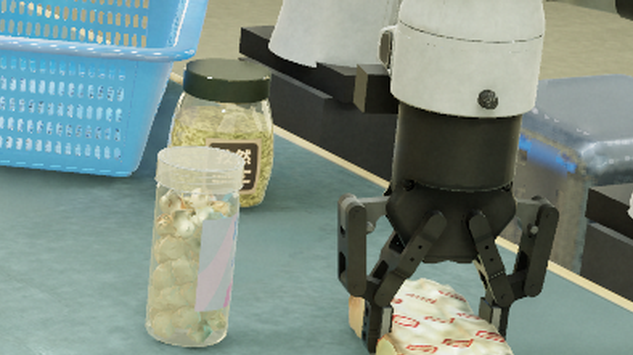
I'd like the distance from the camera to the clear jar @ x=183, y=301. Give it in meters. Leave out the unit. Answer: 1.72
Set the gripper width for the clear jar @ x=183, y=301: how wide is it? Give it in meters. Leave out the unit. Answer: 0.05
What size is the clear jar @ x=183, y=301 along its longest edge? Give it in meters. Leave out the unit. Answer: 0.10
